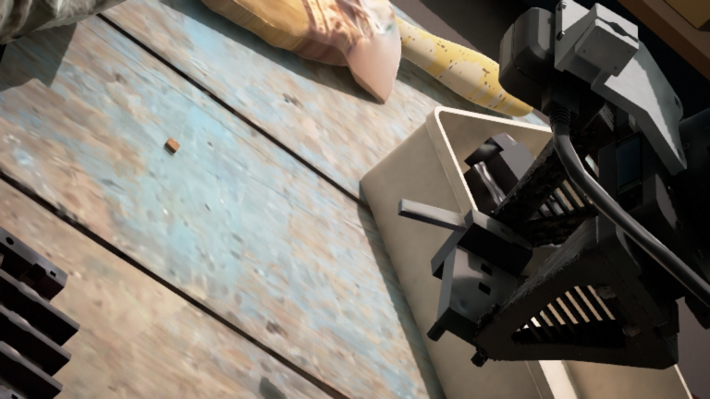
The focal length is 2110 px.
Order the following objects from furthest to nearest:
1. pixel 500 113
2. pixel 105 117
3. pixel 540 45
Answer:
pixel 500 113, pixel 105 117, pixel 540 45

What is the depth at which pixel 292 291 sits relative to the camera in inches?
38.65

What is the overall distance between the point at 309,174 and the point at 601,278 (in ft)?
0.90

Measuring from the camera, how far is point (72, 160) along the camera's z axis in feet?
3.02

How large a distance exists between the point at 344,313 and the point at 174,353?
0.14 meters

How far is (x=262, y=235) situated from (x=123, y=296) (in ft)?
0.40

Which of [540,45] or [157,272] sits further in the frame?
[157,272]

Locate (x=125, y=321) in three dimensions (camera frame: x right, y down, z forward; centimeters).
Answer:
(-9.6, 5.1, 87.6)

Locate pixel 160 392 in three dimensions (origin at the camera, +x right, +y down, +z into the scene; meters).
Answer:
(-0.080, 0.079, 0.864)

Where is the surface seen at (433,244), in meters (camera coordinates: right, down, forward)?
(0.039, 0.022, 1.043)

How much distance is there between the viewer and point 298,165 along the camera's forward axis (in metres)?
1.06

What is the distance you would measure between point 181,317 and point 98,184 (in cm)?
7.1

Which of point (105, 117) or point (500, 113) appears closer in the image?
point (105, 117)

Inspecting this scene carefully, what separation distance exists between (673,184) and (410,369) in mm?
220

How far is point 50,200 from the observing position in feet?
2.93

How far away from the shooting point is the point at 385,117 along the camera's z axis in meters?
1.16

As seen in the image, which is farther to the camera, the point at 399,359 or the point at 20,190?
the point at 399,359

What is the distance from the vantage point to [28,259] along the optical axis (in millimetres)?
736

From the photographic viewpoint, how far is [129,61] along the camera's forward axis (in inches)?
39.60

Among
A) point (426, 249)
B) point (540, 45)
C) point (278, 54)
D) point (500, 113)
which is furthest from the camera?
point (500, 113)

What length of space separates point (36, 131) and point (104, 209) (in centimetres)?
4.5

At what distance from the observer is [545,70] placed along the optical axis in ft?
2.71

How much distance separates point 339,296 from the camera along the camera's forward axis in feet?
3.31
